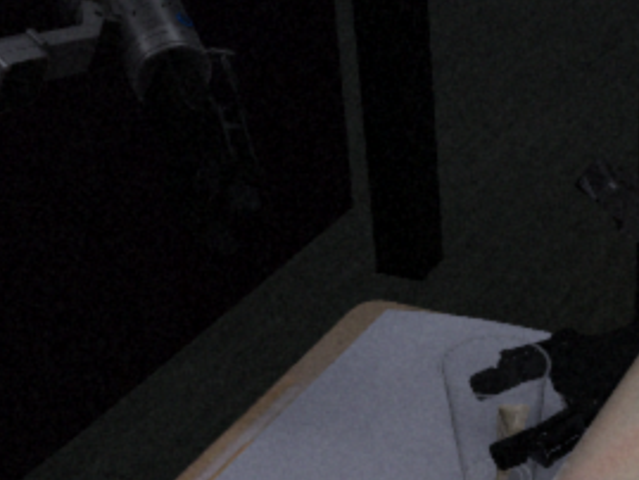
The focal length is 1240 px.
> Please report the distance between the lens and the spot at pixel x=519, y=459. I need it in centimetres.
77 centimeters
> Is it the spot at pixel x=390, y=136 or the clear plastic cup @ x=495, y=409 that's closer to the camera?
the clear plastic cup @ x=495, y=409
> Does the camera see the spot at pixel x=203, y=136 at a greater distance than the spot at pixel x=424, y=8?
nope
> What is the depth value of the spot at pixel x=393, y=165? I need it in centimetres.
236 centimeters
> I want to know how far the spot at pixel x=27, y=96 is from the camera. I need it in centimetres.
81 centimeters
